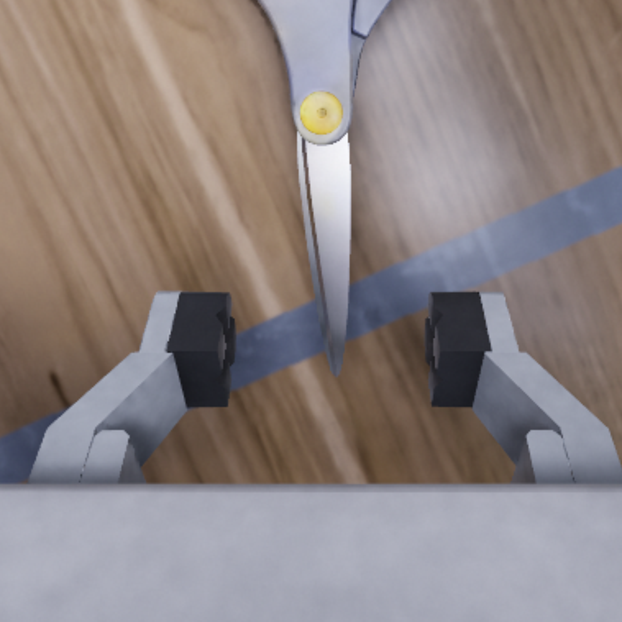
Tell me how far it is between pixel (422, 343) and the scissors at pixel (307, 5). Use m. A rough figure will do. 0.12 metres
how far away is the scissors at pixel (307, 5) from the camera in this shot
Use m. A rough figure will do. 0.21 metres
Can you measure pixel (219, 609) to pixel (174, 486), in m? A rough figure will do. 0.02 metres
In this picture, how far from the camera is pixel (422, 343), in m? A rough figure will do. 0.25 metres
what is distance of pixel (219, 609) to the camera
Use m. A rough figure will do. 0.09 metres
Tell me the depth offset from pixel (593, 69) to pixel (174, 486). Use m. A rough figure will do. -0.12 metres
